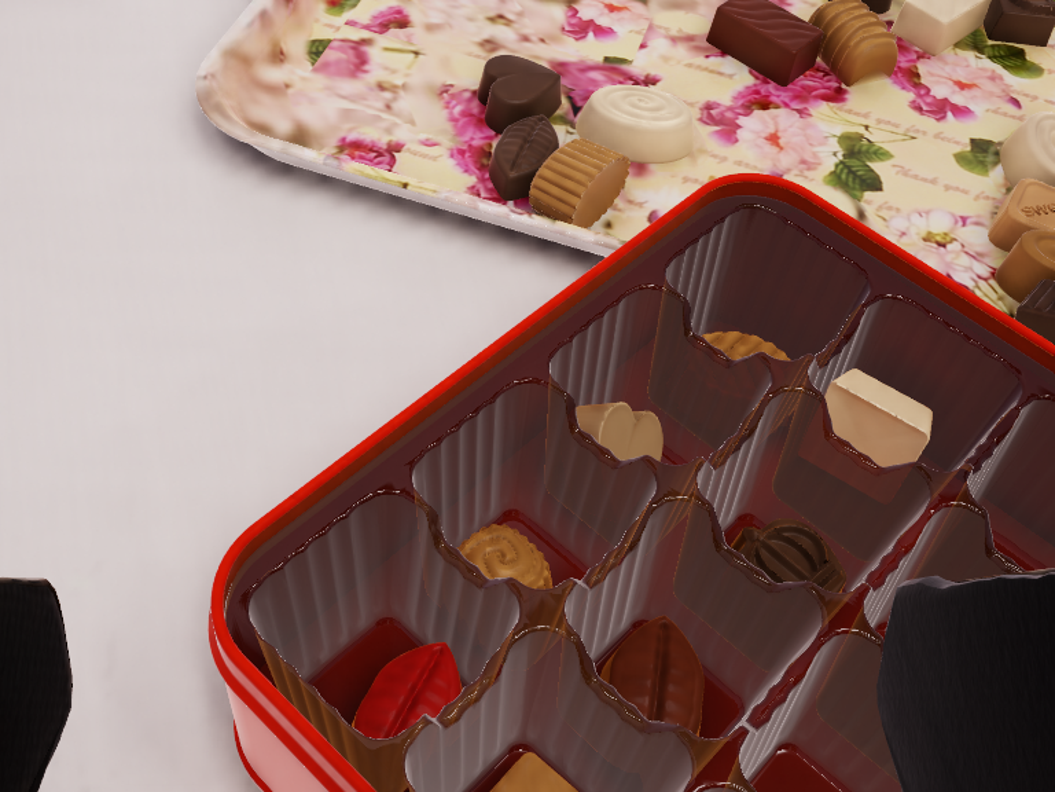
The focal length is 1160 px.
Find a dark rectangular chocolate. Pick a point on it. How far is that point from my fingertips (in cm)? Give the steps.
Where the fingertips would meet: pixel (477, 574), depth ≈ 8.7 cm
Dark rectangular chocolate: pixel (739, 29), depth ≈ 41.1 cm
Ahead = object depth - fingertip depth = 41.1 - 8.7 = 32.4 cm
Right of the fingertips ≈ 7.9 cm
Down from the fingertips ≈ -14.2 cm
Distance = sqrt(ahead^2 + right^2 + down^2) = sqrt(32.4^2 + 7.9^2 + (-14.2)^2) = 36.2 cm
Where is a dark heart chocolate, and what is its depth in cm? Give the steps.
Location: (503, 84)
Opposite edges: (479, 101), (560, 75)
Apparent size = sqrt((560 - 479)^2 + (101 - 75)^2) = 85 px
Real size ≈ 2.8 cm
Depth = focal length * real size / apparent size = 1160 * 2.8 / 85 = 38.2 cm
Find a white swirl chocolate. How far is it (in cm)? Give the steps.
Location: (640, 113)
Opposite edges: (575, 124), (693, 124)
Apparent size = 693 - 575 = 118 px
Real size ≈ 3.8 cm
Depth = focal length * real size / apparent size = 1160 * 3.8 / 118 = 37.4 cm
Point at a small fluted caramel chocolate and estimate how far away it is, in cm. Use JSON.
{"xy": [562, 189], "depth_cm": 34.4}
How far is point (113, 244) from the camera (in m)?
0.34
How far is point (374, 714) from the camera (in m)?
0.24
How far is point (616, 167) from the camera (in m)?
0.35
